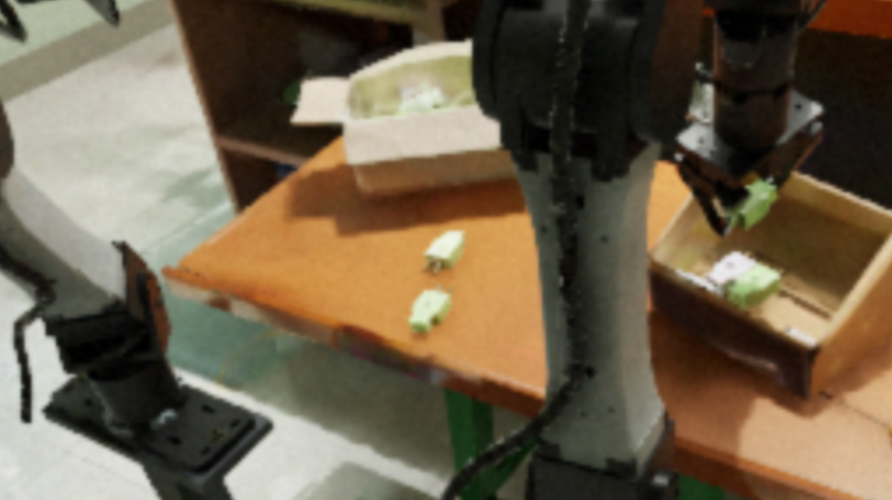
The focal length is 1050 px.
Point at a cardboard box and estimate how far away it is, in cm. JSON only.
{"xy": [439, 131], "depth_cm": 110.1}
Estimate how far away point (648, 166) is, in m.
0.51
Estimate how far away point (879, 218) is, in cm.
84.8
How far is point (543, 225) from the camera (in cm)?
52.8
